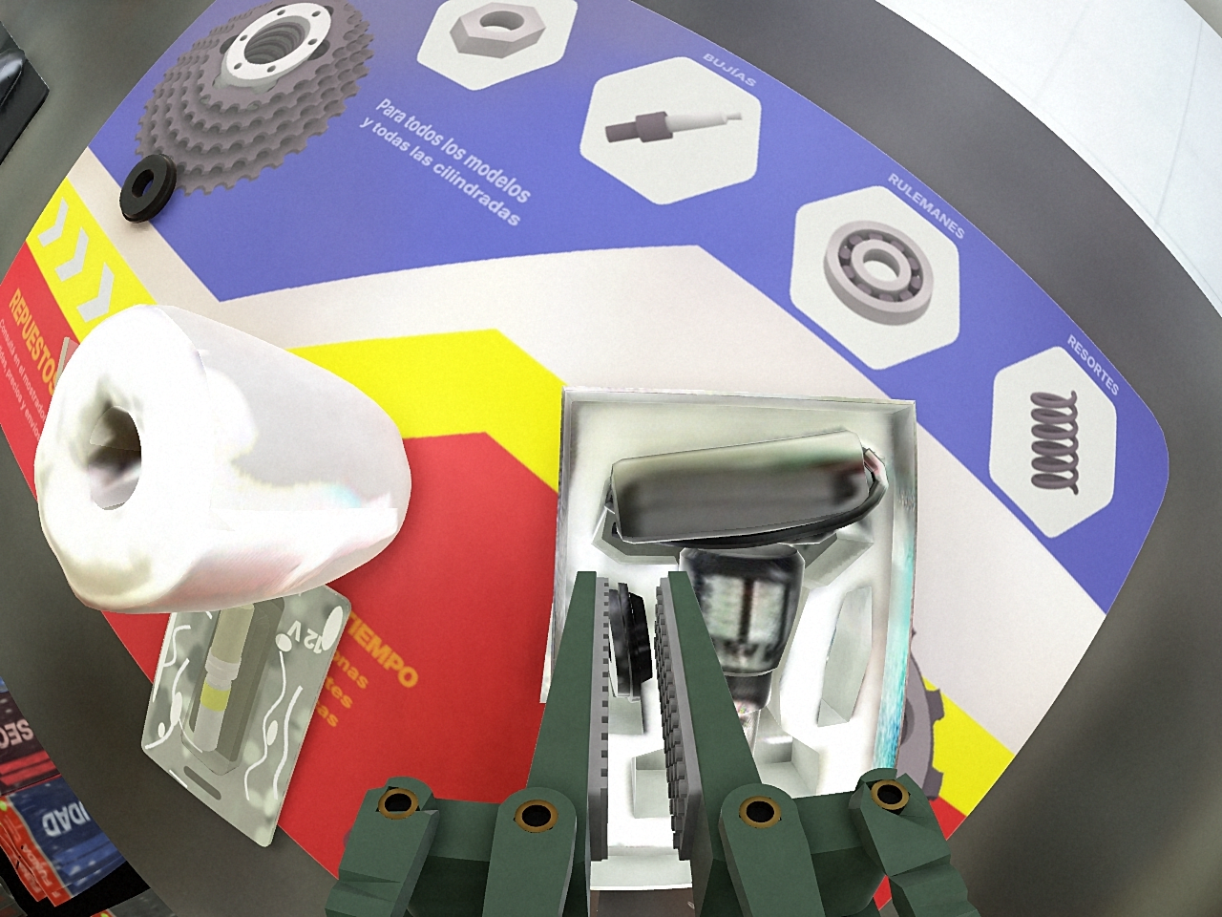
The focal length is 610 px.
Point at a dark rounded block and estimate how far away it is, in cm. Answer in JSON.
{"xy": [831, 498], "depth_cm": 15.6}
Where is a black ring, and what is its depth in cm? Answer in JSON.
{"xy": [160, 166], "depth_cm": 22.9}
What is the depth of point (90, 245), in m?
0.24
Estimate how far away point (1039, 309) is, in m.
0.21
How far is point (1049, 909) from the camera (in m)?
0.18
